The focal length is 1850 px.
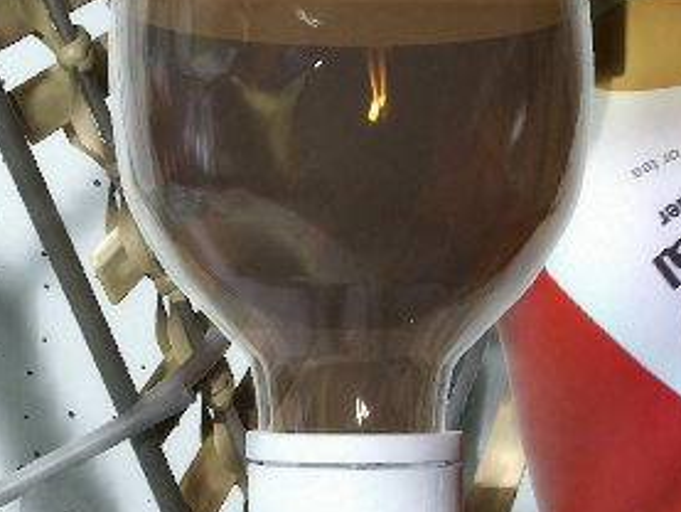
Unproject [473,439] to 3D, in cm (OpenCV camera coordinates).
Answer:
(2.8, 3.9, 39.1)

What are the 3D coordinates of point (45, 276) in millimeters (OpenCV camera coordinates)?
(-61, 4, 382)

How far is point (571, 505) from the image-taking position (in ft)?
0.832

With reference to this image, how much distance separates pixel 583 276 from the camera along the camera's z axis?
265mm

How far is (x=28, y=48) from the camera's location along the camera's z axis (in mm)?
361

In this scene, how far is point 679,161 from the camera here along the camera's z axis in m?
0.268

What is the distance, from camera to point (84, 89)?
270 mm

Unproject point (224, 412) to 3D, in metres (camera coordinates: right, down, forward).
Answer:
(-0.018, 0.024, 0.292)

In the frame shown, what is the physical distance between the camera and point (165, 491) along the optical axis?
0.283m

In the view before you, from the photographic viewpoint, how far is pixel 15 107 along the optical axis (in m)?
0.262

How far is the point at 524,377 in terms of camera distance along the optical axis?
0.274 metres

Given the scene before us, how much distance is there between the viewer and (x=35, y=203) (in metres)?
0.264
